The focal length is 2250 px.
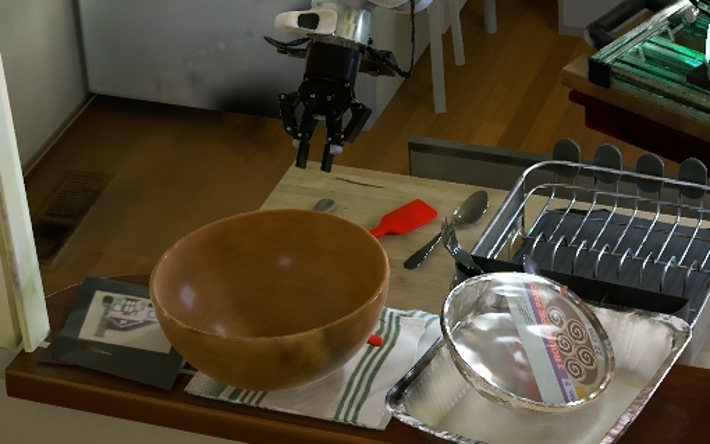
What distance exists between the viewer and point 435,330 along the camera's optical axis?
2.720 metres

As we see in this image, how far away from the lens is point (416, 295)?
3070mm

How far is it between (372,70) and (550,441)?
0.822 metres

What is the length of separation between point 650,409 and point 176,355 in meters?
0.568

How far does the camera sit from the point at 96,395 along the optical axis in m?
2.672

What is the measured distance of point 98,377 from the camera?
2.686m

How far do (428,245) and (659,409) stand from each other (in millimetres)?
651

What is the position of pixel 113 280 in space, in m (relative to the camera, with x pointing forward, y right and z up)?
(2.815, -0.302, -0.073)

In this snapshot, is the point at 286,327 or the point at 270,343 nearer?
the point at 270,343

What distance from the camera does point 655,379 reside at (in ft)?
8.290

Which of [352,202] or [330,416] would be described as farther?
[352,202]

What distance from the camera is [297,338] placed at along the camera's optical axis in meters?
2.503

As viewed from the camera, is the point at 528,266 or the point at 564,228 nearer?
the point at 528,266

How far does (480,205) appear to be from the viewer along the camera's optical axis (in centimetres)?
322.3

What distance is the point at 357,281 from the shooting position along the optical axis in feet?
8.848

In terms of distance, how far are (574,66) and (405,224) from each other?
1.725ft

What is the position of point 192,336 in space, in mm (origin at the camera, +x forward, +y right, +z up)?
(2530, -182, -128)
